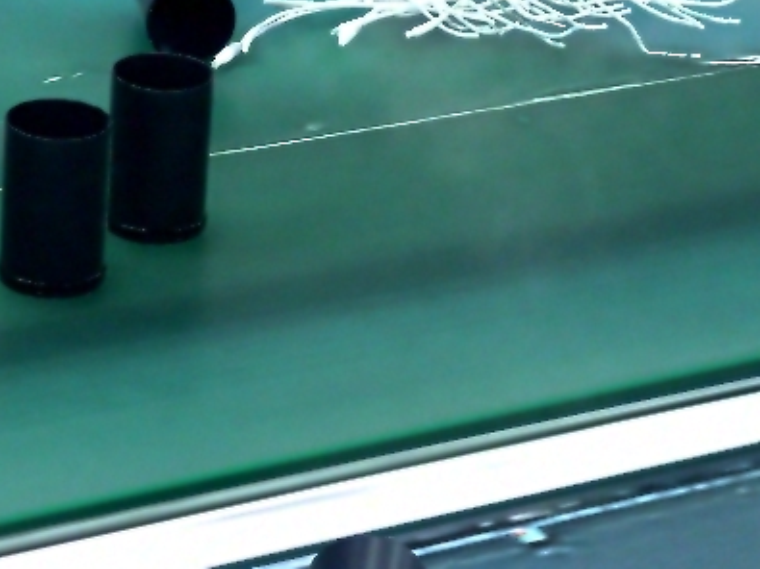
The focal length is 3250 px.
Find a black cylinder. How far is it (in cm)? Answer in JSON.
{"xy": [168, 152], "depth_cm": 189.4}
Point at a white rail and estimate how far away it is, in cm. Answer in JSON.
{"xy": [668, 423], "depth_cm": 174.6}
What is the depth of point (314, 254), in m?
1.924
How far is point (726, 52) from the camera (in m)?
2.270
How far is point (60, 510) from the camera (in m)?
1.630
